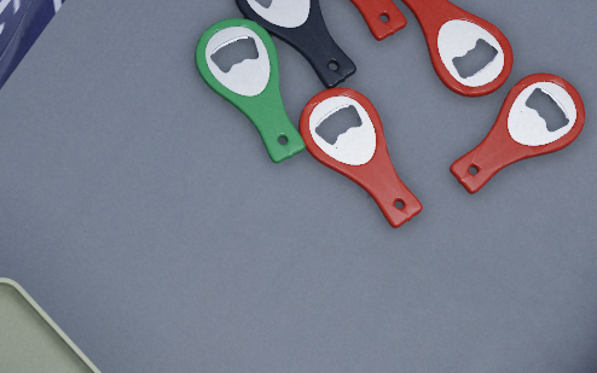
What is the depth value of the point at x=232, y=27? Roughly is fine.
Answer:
around 1.5 meters
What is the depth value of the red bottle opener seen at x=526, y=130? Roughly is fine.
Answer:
around 1.5 meters
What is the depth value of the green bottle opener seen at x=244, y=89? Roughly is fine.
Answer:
around 1.5 meters
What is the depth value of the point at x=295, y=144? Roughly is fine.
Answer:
around 1.5 meters
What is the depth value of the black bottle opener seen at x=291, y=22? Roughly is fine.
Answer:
around 1.5 meters
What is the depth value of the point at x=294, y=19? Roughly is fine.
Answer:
around 1.5 meters
